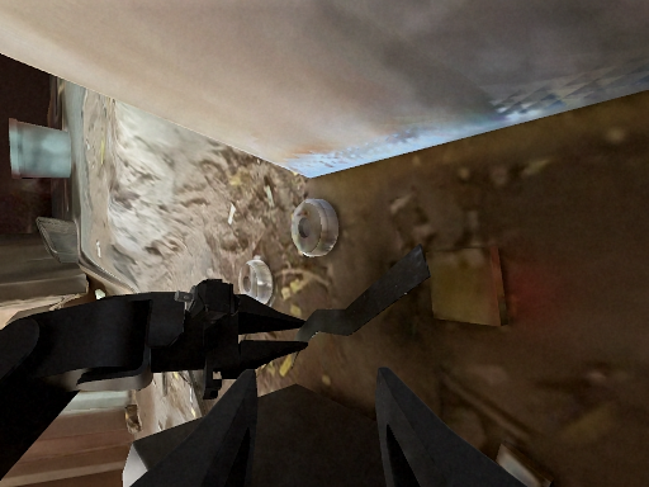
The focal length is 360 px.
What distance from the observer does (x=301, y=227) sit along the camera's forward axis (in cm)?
49.3

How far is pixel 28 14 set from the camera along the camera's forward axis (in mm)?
254

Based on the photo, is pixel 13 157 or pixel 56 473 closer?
pixel 13 157

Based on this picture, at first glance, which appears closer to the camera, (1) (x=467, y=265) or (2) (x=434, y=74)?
(2) (x=434, y=74)

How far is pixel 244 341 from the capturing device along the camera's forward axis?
32.6cm

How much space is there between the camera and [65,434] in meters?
1.269

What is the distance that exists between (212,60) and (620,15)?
9.97 inches

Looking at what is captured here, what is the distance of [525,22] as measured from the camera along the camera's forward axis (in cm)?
19.7

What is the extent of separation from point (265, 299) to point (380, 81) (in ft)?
1.379

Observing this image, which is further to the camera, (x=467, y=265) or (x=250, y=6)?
(x=467, y=265)

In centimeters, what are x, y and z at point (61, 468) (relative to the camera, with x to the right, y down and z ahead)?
(-93.9, 80.3, 129.1)

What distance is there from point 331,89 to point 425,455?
10.80 inches

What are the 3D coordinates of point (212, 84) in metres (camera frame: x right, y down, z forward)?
(-0.095, -0.135, 0.307)

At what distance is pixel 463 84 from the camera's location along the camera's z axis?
25.6 cm

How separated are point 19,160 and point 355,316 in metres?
1.401

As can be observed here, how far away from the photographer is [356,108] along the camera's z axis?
12.18 inches

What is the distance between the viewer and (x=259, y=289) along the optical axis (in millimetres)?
587
